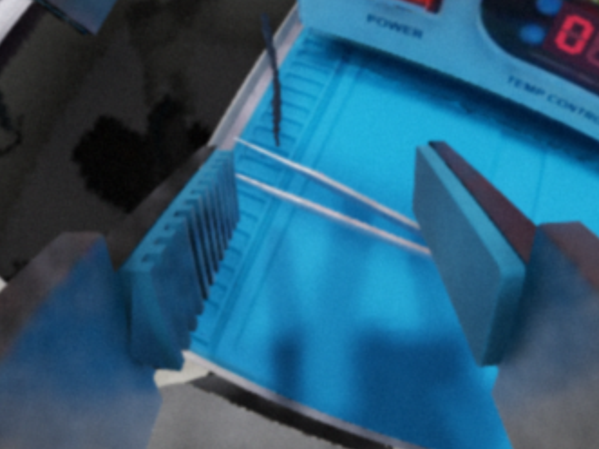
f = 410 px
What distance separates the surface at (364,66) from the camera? 15.2 centimeters
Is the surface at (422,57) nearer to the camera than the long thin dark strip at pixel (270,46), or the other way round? the surface at (422,57)
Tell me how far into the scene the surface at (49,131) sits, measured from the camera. 15.4 centimeters
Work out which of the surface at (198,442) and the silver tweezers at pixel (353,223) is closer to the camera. the silver tweezers at pixel (353,223)
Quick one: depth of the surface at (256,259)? 13.6 centimeters
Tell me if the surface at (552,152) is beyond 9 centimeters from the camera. yep
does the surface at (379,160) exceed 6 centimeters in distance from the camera yep
